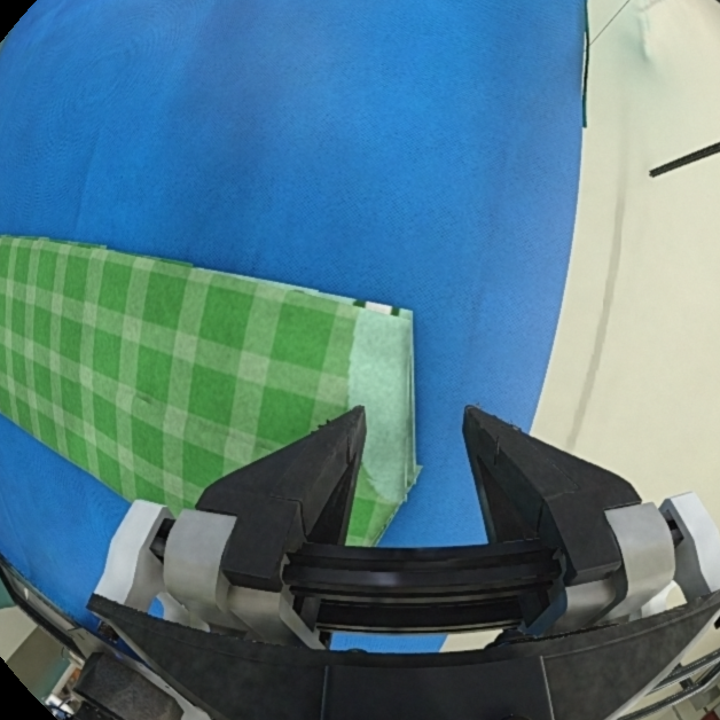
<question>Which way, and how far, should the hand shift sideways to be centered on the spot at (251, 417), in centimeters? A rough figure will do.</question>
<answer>I need to move sideways to line up with the spot at (251, 417), and the move is 8 cm to the left.</answer>
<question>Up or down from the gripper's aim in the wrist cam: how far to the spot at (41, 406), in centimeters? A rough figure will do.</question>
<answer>From the hand camera's perspective, the spot at (41, 406) is offset from the gripper centerline by 2 cm down.</answer>
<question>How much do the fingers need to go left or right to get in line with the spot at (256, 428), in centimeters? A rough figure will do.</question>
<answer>Relative to the jaws, the side-to-side position of the spot at (256, 428) is 8 cm to the left.</answer>
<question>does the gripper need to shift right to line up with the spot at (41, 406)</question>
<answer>no</answer>
